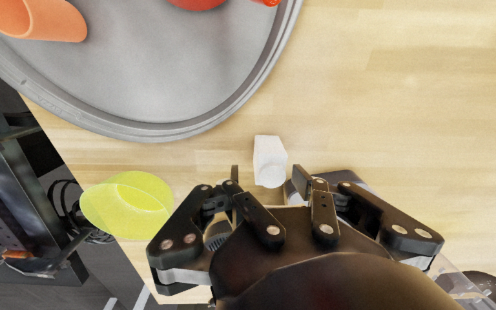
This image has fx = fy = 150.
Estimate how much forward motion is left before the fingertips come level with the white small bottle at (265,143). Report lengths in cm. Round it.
3 centimetres
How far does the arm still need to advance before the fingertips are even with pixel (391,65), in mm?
35 millimetres
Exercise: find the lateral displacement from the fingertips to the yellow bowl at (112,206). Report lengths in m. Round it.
0.24 metres to the left
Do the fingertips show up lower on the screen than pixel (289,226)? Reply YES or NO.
NO
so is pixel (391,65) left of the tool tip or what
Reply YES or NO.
NO
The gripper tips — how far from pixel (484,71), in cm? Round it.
29 centimetres
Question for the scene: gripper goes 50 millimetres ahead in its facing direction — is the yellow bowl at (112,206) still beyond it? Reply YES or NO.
YES
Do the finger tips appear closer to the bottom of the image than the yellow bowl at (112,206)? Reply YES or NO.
NO
